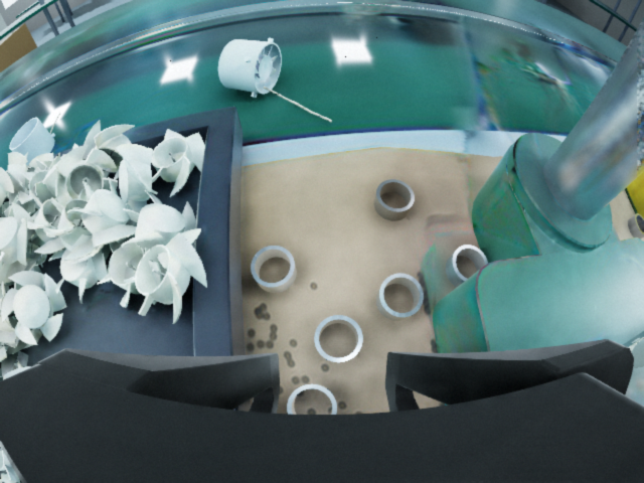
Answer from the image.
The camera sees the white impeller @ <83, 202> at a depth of 5.4 inches.
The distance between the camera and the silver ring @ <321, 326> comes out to 5.6 inches.
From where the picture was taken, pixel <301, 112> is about 9.8 inches away.
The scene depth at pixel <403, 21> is 14.0 inches.
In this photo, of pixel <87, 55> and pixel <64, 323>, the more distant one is pixel <87, 55>.
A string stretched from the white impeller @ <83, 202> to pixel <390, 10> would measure 19.1 inches.
